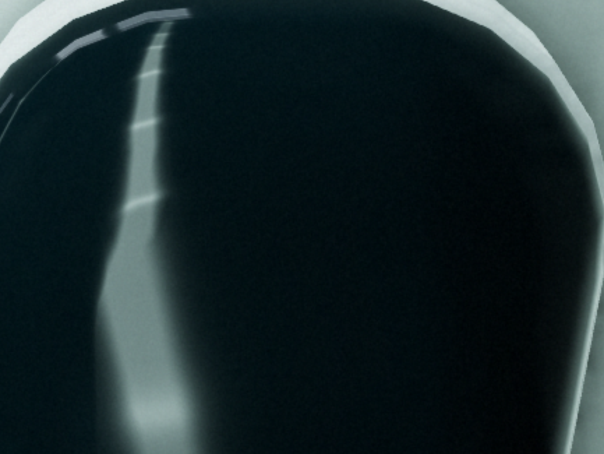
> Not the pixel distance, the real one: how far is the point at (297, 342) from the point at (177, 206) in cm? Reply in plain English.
distance from the point at (297, 342) to the point at (177, 206) is roughly 1.3 centimetres
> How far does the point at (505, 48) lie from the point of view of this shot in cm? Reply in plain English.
The point at (505, 48) sits 8.5 centimetres from the camera.
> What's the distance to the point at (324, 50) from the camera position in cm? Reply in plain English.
Along the camera's viewing axis, the point at (324, 50) is 8.1 centimetres out.
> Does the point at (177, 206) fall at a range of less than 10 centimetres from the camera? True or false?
true
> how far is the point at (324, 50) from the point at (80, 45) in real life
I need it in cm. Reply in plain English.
The point at (80, 45) and the point at (324, 50) are 1.6 centimetres apart.
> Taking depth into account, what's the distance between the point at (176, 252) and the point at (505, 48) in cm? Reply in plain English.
In the real scene, the point at (176, 252) and the point at (505, 48) are separated by 2.6 centimetres, point to point.
